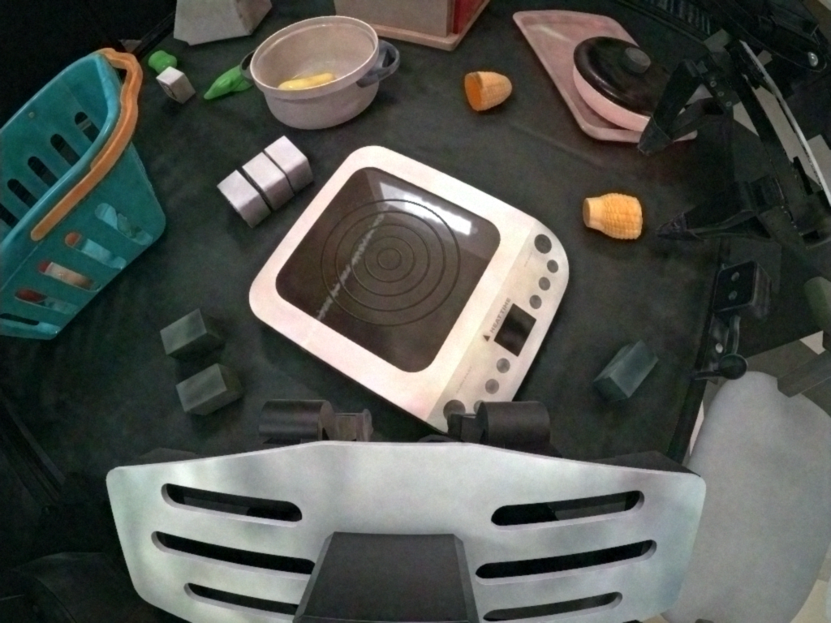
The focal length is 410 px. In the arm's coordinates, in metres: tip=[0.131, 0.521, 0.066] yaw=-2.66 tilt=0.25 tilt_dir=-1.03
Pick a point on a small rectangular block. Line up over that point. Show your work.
Small rectangular block: at (213, 385)
Spot straight below the gripper: (412, 429)
Offset right in the picture ≈ -0.128 m
Offset up in the picture ≈ 0.022 m
Picture right, in the arm's axes = (cos(yaw), sin(yaw)) = (cos(-2.66), sin(-2.66)) = (-0.886, -0.463)
Picture up, in the arm's axes = (-sin(yaw), cos(yaw)) = (0.463, -0.886)
Move = offset right * picture right + offset up * picture up = -0.128 * (-0.886, -0.463) + 0.022 * (0.463, -0.886) = (0.124, 0.040) m
Target = tip + move = (0.131, 0.521) + (0.124, 0.040) = (0.255, 0.561) m
Distance to move = sqrt(0.124^2 + 0.040^2) = 0.130 m
Lined up before moving (within 0.02 m)? 0.130 >= 0.02, so no
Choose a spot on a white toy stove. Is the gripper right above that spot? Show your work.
White toy stove: at (362, 304)
Spot straight below the gripper: (412, 429)
Offset right in the picture ≈ -0.030 m
Offset up in the picture ≈ 0.074 m
Picture right, in the arm's axes = (cos(yaw), sin(yaw)) = (cos(-2.66), sin(-2.66)) = (-0.886, -0.463)
Picture up, in the arm's axes = (-sin(yaw), cos(yaw)) = (0.463, -0.886)
Move = offset right * picture right + offset up * picture up = -0.030 * (-0.886, -0.463) + 0.074 * (0.463, -0.886) = (0.061, -0.052) m
Target = tip + move = (0.131, 0.521) + (0.061, -0.052) = (0.192, 0.469) m
Distance to move = sqrt(0.061^2 + (-0.052)^2) = 0.080 m
Lined up (within 0.02 m)? 0.080 >= 0.02, so no
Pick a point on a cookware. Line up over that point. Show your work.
Cookware: at (643, 90)
Spot straight below the gripper: (412, 429)
Offset right in the picture ≈ 0.210 m
Offset up in the picture ≈ 0.275 m
Picture right, in the arm's axes = (cos(yaw), sin(yaw)) = (cos(-2.66), sin(-2.66)) = (-0.886, -0.463)
Picture up, in the arm's axes = (-sin(yaw), cos(yaw)) = (0.463, -0.886)
Move = offset right * picture right + offset up * picture up = 0.210 * (-0.886, -0.463) + 0.275 * (0.463, -0.886) = (-0.059, -0.341) m
Target = tip + move = (0.131, 0.521) + (-0.059, -0.341) = (0.072, 0.180) m
Distance to move = sqrt((-0.059)^2 + (-0.341)^2) = 0.346 m
Lined up before moving (within 0.02 m)? 0.346 >= 0.02, so no
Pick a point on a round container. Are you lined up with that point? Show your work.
Round container: at (341, 40)
Spot straight below the gripper: (412, 429)
Offset right in the picture ≈ -0.070 m
Offset up in the picture ≈ 0.349 m
Picture right, in the arm's axes = (cos(yaw), sin(yaw)) = (cos(-2.66), sin(-2.66)) = (-0.886, -0.463)
Picture up, in the arm's axes = (-sin(yaw), cos(yaw)) = (0.463, -0.886)
Move = offset right * picture right + offset up * picture up = -0.070 * (-0.886, -0.463) + 0.349 * (0.463, -0.886) = (0.224, -0.277) m
Target = tip + move = (0.131, 0.521) + (0.224, -0.277) = (0.355, 0.244) m
Distance to move = sqrt(0.224^2 + (-0.277)^2) = 0.356 m
Lined up (within 0.02 m)? 0.356 >= 0.02, so no
